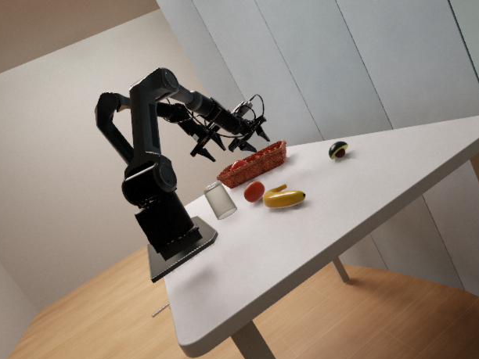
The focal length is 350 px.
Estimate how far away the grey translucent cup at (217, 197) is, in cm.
102.1
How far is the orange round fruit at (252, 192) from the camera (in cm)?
93.3
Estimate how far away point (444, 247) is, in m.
1.328
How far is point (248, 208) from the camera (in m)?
0.996
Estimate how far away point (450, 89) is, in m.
0.906
